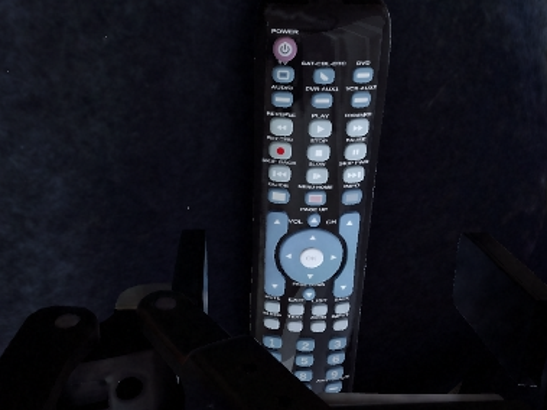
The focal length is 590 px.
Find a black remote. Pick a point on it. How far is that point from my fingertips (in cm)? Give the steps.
Where the fingertips would meet: pixel (326, 251), depth ≈ 16.9 cm
Black remote: pixel (334, 146), depth ≈ 22.1 cm
Ahead = object depth - fingertip depth = 22.1 - 16.9 = 5.2 cm
Right of the fingertips ≈ 1.3 cm
Down from the fingertips ≈ -3.1 cm
Straight-line distance = √(ahead² + right² + down²) = √(5.2² + 1.3² + (-3.1)²) = 6.2 cm
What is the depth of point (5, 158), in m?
0.219
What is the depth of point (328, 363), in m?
0.258
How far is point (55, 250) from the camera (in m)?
0.230
